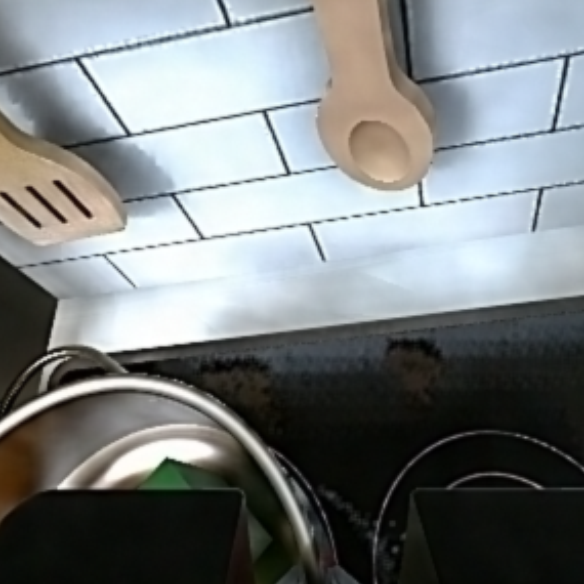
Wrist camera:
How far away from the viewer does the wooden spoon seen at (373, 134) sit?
around 17.7cm
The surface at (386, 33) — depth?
around 13.6cm
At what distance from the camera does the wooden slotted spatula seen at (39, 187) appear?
around 19.0cm
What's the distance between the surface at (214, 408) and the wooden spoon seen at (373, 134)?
around 9.2cm
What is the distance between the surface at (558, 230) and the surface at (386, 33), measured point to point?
around 16.8cm
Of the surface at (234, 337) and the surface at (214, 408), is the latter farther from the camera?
no
